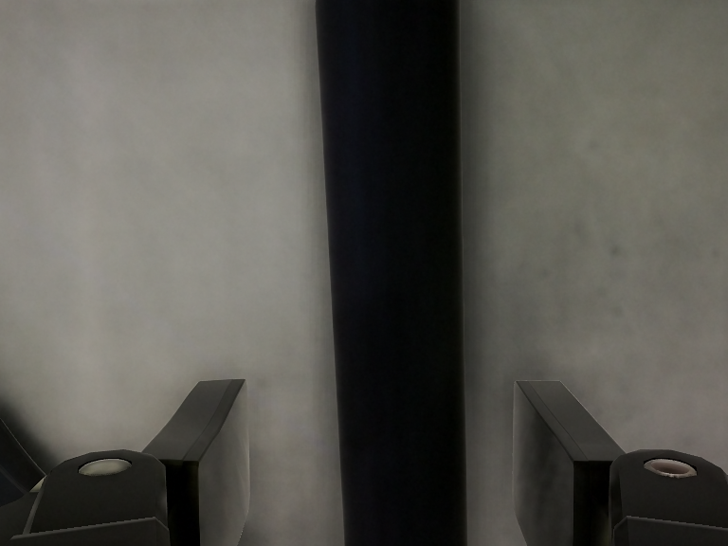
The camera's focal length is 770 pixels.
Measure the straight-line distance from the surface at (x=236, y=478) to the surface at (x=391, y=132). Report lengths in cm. approximately 5.6 cm
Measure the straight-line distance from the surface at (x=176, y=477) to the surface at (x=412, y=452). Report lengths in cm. approximately 4.8 cm
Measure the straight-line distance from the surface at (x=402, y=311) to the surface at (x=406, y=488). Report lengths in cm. approximately 2.9 cm
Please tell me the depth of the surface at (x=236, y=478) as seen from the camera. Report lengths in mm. approximately 109 mm
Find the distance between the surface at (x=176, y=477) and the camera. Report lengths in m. approximately 0.086 m
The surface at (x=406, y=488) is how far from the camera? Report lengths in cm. approximately 12.4 cm
